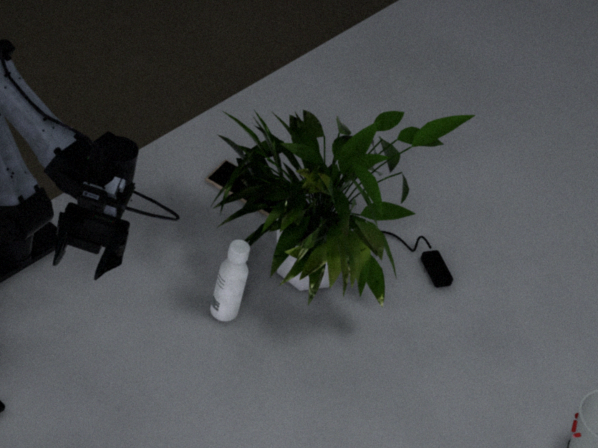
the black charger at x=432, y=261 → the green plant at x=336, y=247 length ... 0.33 metres.
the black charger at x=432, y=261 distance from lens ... 3.24 metres.
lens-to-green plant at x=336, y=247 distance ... 2.96 metres.
